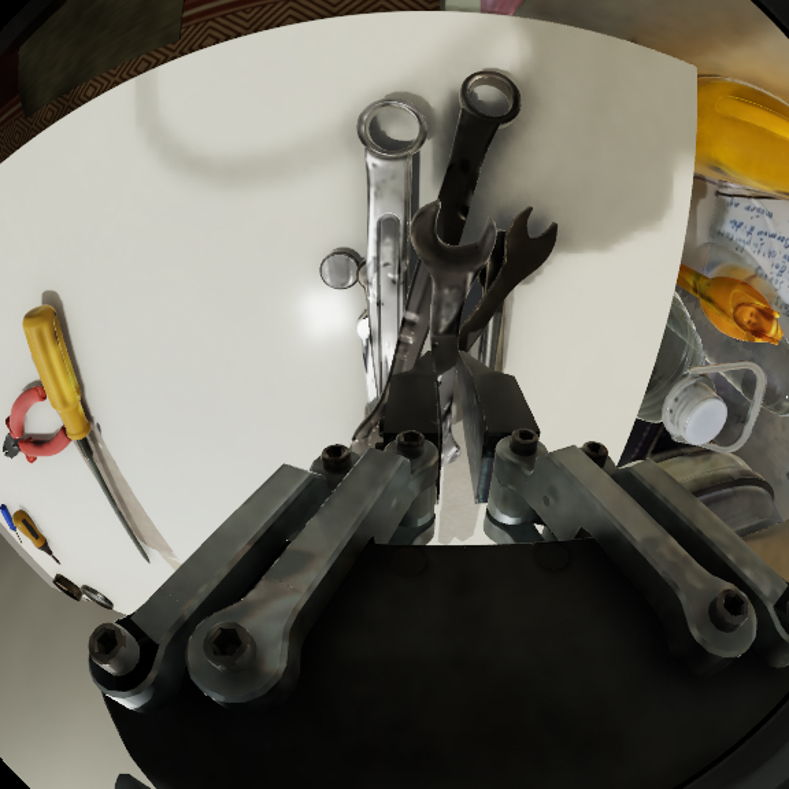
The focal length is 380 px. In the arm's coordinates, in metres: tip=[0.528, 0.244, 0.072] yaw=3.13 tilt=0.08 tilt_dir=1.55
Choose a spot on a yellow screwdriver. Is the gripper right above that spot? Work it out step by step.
Yellow screwdriver: at (37, 334)
Spot straight below the gripper: (440, 322)
Gap right in the picture: about -0.223 m
Gap up in the picture: about 0.015 m (as if seen from straight overhead; perspective puts the point's pixel below the landing spot)
Picture right, in the arm's axes = (cos(yaw), sin(yaw)) = (cos(3.13), sin(3.13)) = (-1.000, 0.012)
Picture up, in the arm's axes = (-sin(yaw), cos(yaw)) = (-0.012, -1.000)
Move = gap right * picture right + gap up * picture up = -0.223 * (-1.000, 0.012) + 0.015 * (-0.012, -1.000) = (0.223, -0.018) m
New position = tip + move = (0.528, 0.244) + (0.223, -0.018) = (0.751, 0.226) m
Length of the move = sqrt(0.223^2 + (-0.018)^2) = 0.224 m
Lined up (within 0.02 m)? 0.224 >= 0.02, so no
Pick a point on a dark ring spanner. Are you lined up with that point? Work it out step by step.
Dark ring spanner: at (474, 129)
Spot straight below the gripper: (440, 322)
Gap right in the picture: about 0.009 m
Gap up in the picture: about 0.079 m
Picture right, in the arm's axes = (cos(yaw), sin(yaw)) = (cos(3.13), sin(3.13)) = (-1.000, 0.012)
Picture up, in the arm's axes = (-sin(yaw), cos(yaw)) = (-0.012, -1.000)
Move = gap right * picture right + gap up * picture up = 0.009 * (-1.000, 0.012) + 0.079 * (-0.012, -1.000) = (-0.010, -0.079) m
New position = tip + move = (0.528, 0.244) + (-0.010, -0.079) = (0.518, 0.165) m
Length of the move = sqrt((-0.010)^2 + (-0.079)^2) = 0.080 m
Lined up (within 0.02 m)? 0.080 >= 0.02, so no
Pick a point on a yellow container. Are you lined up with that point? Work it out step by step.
Yellow container: at (745, 133)
Spot straight below the gripper: (440, 322)
Gap right in the picture: about 0.285 m
Gap up in the picture: about 0.153 m
Picture right, in the arm's axes = (cos(yaw), sin(yaw)) = (cos(3.13), sin(3.13)) = (-1.000, 0.012)
Picture up, in the arm's axes = (-sin(yaw), cos(yaw)) = (-0.012, -1.000)
Move = gap right * picture right + gap up * picture up = 0.285 * (-1.000, 0.012) + 0.153 * (-0.012, -1.000) = (-0.287, -0.150) m
New position = tip + move = (0.528, 0.244) + (-0.287, -0.150) = (0.241, 0.094) m
Length of the move = sqrt((-0.287)^2 + (-0.150)^2) = 0.324 m
Lined up (within 0.02 m)? 0.324 >= 0.02, so no
